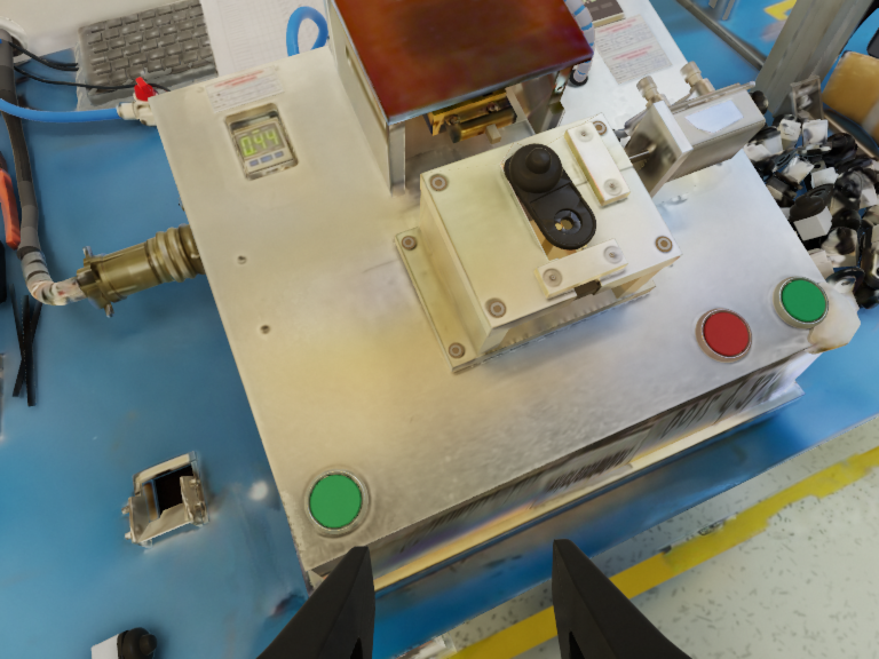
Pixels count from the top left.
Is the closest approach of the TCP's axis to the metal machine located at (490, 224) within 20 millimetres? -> No.
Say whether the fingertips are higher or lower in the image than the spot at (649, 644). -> Higher.
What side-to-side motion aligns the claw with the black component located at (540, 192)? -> Right by 40 millimetres.
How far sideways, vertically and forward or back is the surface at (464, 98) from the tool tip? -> Right by 6 millimetres, then up by 82 millimetres, then forward by 199 millimetres.
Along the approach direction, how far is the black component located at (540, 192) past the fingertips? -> 175 millimetres.
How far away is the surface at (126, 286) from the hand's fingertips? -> 391 millimetres.
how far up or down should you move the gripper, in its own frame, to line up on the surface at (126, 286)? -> Down by 45 millimetres.
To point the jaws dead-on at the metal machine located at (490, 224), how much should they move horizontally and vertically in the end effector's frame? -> Right by 17 millimetres, then up by 30 millimetres.
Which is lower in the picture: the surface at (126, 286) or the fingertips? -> The fingertips.
